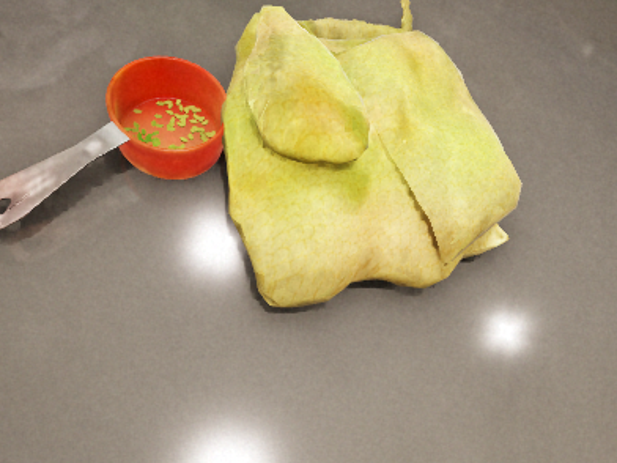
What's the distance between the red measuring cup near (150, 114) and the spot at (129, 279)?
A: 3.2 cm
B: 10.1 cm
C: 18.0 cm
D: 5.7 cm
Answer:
B
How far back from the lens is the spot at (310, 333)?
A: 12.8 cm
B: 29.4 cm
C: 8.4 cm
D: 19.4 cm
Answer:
B
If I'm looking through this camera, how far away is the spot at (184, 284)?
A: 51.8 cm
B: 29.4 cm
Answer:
B
